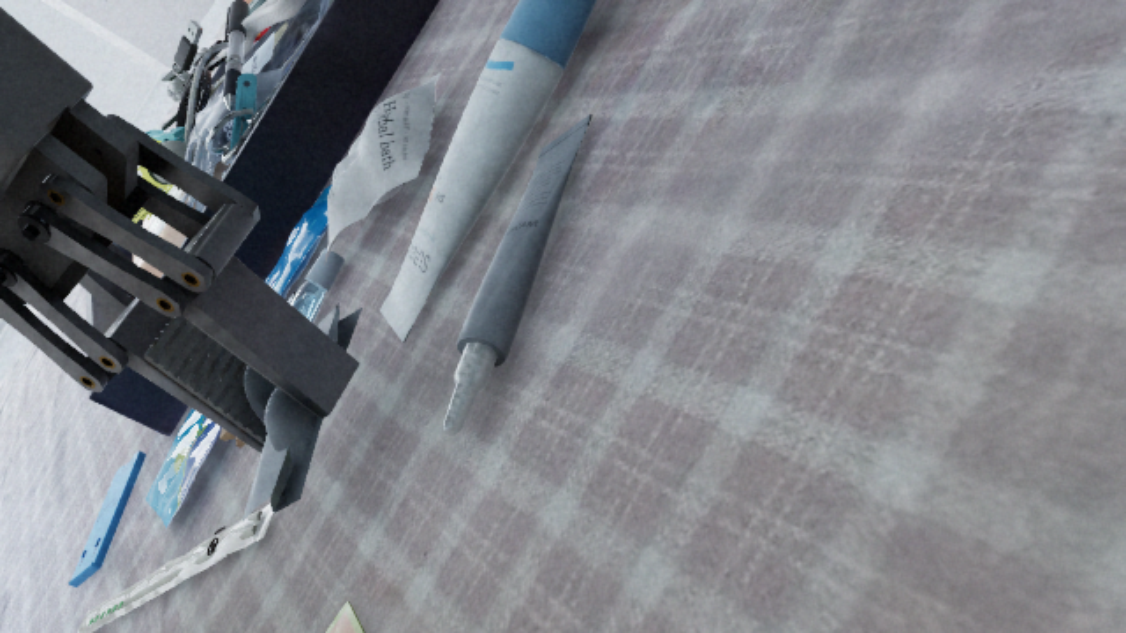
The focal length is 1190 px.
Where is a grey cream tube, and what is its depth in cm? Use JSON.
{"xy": [516, 271], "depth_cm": 36.7}
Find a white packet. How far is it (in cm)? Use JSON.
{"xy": [405, 130], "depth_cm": 52.6}
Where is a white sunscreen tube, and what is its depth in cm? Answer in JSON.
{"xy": [488, 130], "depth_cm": 43.2}
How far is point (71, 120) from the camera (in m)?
0.349
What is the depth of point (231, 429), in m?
0.415
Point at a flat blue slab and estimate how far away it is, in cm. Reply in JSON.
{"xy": [113, 502], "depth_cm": 67.5}
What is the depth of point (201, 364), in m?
0.411
